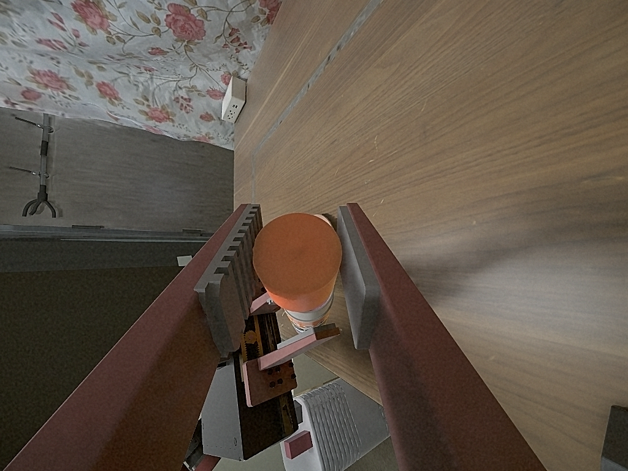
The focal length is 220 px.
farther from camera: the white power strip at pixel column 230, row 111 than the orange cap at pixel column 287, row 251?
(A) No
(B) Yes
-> (B)
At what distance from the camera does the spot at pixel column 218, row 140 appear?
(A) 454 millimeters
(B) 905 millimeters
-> (B)
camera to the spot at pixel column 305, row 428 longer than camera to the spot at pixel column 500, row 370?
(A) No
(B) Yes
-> (B)
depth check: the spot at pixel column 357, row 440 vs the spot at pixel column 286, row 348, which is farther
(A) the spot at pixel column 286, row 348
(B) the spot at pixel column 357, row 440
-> (B)
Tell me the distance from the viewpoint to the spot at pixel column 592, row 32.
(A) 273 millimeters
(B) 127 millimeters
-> (B)
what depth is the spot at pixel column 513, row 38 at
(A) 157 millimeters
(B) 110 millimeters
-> (A)
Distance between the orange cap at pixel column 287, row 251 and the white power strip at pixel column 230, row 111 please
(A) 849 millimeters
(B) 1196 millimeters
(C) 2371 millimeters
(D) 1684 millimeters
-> (A)
